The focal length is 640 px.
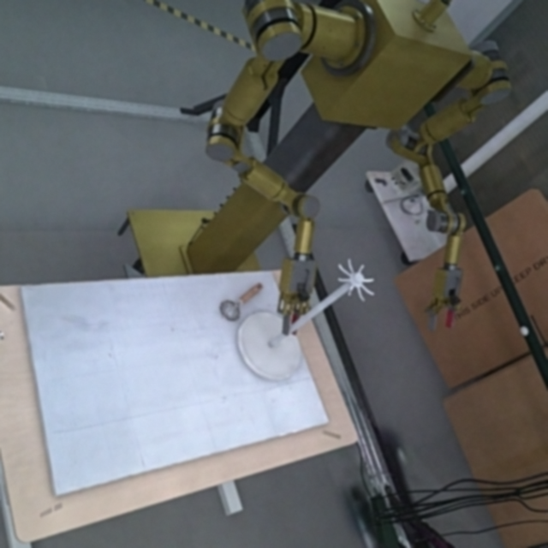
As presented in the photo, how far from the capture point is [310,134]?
1.809 m

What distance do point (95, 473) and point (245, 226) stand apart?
0.923 meters

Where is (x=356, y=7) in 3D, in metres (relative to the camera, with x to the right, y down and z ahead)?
(0.191, -0.616, 1.478)

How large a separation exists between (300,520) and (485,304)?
4.355 feet

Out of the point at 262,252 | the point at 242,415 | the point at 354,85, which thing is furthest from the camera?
the point at 262,252

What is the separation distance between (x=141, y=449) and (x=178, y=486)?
0.132 meters

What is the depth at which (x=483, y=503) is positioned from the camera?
216.1 centimetres

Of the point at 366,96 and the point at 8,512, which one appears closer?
the point at 366,96

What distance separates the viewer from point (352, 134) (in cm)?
179.1

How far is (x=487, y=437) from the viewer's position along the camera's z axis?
292.4 cm

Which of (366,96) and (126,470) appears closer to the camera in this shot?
(126,470)

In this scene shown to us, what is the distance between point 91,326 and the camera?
63.79 inches

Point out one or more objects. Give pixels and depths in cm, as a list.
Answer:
- small mesh strainer (243, 300): 190.6 cm
- white board (118, 384): 158.1 cm
- white stand (269, 342): 187.1 cm

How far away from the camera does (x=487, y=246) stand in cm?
213.2

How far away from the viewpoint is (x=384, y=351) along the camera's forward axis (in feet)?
10.139

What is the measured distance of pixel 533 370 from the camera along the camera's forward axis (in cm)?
273.6

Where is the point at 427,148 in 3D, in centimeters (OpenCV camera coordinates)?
(50.6, -41.3, 210.7)

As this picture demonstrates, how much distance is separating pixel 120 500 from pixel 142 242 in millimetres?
1048
